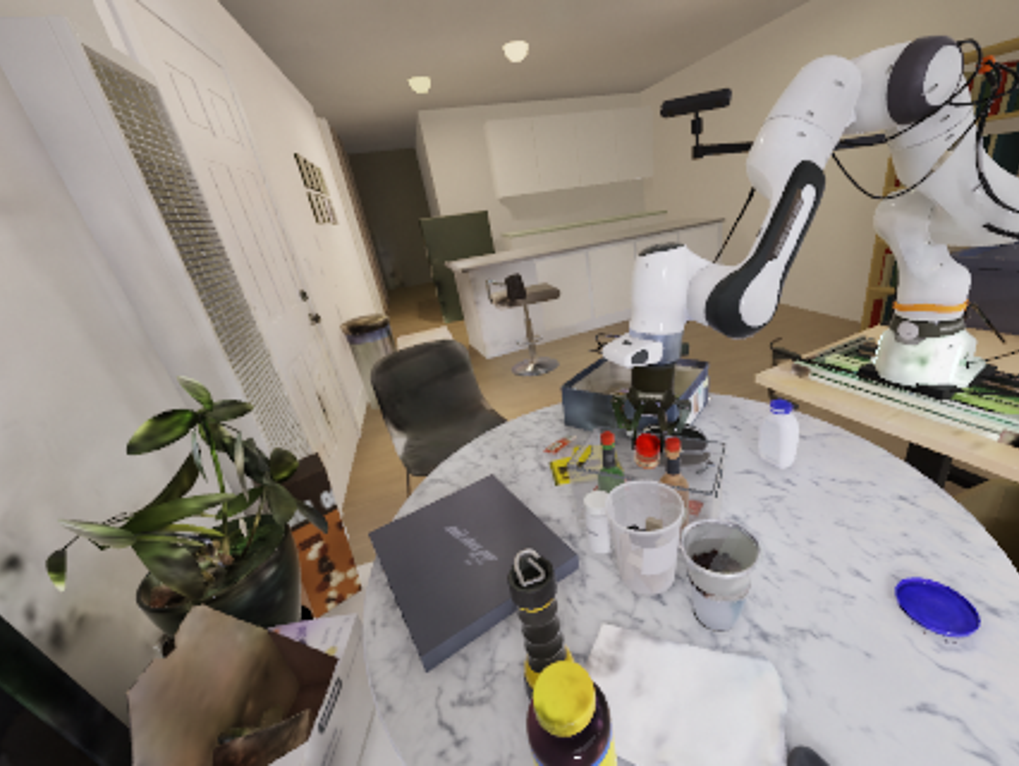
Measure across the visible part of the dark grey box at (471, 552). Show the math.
Physical size ≈ 26.5 cm
Edges: (397, 603), (531, 511)
Apparent size = √((531 - 397)² + (603 - 511)²) = 163 px
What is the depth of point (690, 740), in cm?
46.6
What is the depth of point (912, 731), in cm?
45.2
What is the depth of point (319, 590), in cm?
85.1
